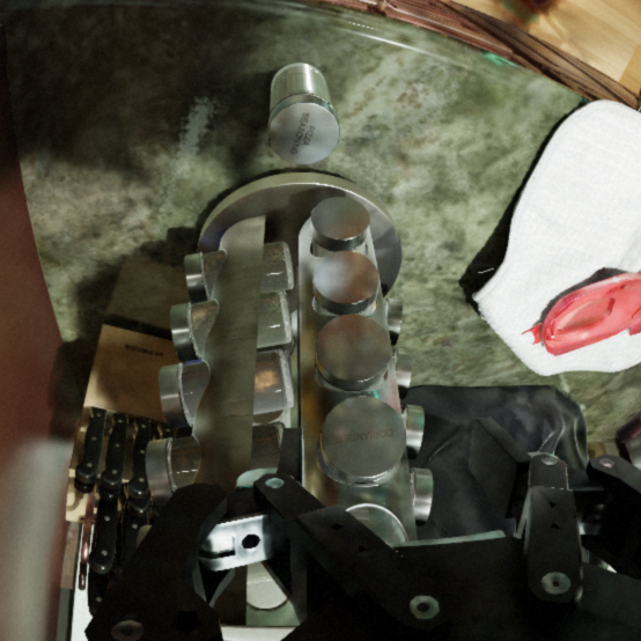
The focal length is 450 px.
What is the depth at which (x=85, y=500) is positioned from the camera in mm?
402

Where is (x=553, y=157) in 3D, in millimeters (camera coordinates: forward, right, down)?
(361, 215, -150)

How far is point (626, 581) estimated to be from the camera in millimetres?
67

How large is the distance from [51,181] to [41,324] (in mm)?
173

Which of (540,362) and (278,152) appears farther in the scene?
(540,362)

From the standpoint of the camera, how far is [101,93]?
29.3 centimetres

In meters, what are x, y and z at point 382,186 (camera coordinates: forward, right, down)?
(0.388, 0.056, -0.119)

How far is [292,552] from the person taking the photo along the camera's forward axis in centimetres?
9.3

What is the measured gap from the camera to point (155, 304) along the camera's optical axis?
1.581ft

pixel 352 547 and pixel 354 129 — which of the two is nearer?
pixel 352 547

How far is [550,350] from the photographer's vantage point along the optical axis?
0.549 meters

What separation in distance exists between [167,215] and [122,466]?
0.236 m

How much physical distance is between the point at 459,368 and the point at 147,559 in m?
0.594

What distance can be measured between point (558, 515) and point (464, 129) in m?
0.338

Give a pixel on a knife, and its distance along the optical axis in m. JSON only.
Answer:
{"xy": [109, 509], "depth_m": 0.360}

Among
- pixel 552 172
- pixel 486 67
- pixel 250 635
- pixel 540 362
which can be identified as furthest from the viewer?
pixel 540 362

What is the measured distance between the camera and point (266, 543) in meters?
0.108

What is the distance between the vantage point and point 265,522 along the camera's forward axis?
107 millimetres
